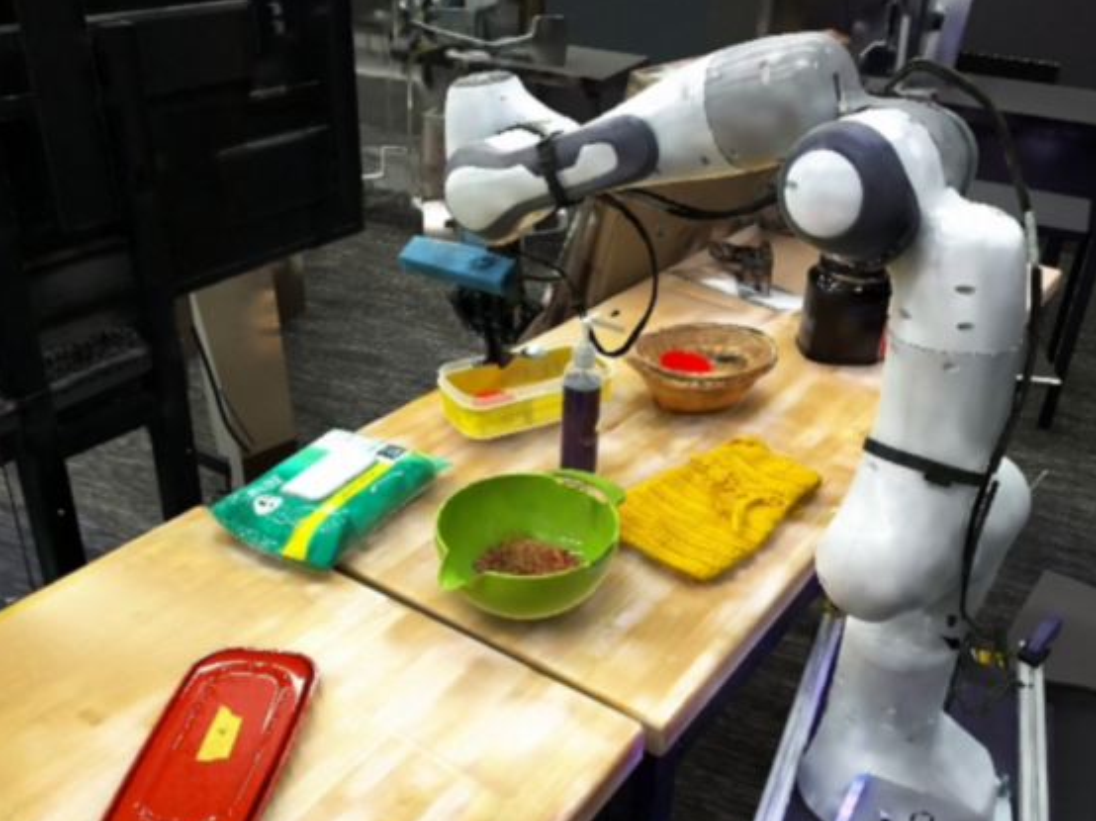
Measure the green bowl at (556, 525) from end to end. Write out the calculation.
Actual size: about 17.9 cm
Edges: (435, 544), (617, 544)
Size in the image = 617 - 435 = 182 px
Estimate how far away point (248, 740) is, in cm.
90.3
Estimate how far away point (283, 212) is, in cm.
223.0
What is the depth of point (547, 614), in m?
1.05
